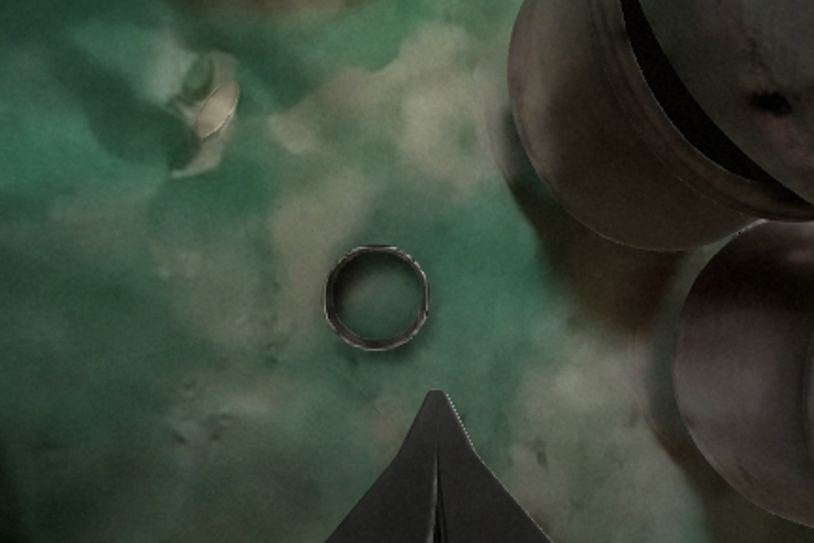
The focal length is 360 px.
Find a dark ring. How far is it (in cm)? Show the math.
Position in the image: (372, 345)
Opposite edges: (322, 297), (429, 297)
Apparent size = 429 - 322 = 107 px
Physical size ≈ 5.8 cm
Depth = focal length · physical size / apparent size = 360 · 5.8 / 107 = 19.5 cm
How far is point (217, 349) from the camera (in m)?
0.206
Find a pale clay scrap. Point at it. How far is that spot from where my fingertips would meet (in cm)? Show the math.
Where the fingertips would meet: at (436, 407), depth ≈ 10.6 cm
Pale clay scrap: at (221, 104), depth ≈ 20.8 cm
Ahead = object depth - fingertip depth = 20.8 - 10.6 = 10.2 cm
Right of the fingertips ≈ -12.5 cm
Down from the fingertips ≈ -13.4 cm
Straight-line distance = √(ahead² + right² + down²) = √(10.2² + (-12.5)² + (-13.4)²) = 21.0 cm
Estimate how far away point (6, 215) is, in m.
0.191
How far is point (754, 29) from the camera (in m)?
0.071
